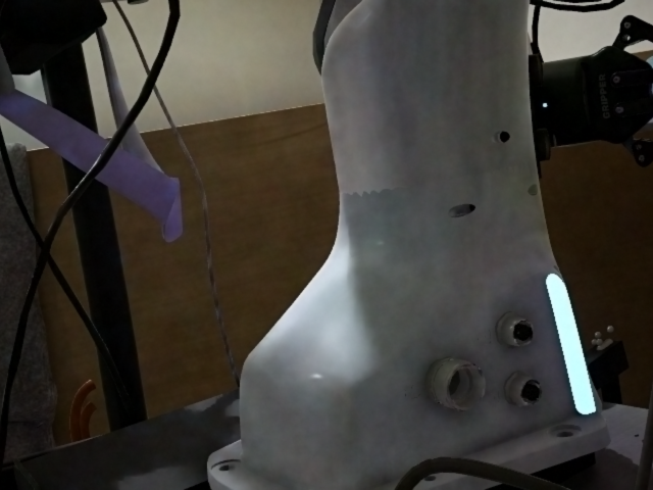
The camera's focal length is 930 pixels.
<question>Who's closer to the camera, the point at (x=181, y=388) or the point at (x=163, y=428)?</question>
<answer>point at (x=163, y=428)</answer>
<question>closer one? the point at (x=172, y=267) / the point at (x=547, y=240)</question>
<answer>point at (x=547, y=240)</answer>
<question>Need to know the nearer one: the point at (x=360, y=11) or the point at (x=293, y=297).</question>
<answer>point at (x=360, y=11)</answer>
<question>Find the depth of the point at (x=494, y=403). Use centimeters. Digits only.</question>
<answer>45.9</answer>
<question>Checking: how far is the point at (x=494, y=403) from the point at (x=547, y=240)? Use centimeters. Digits only.</question>
<answer>9.7</answer>
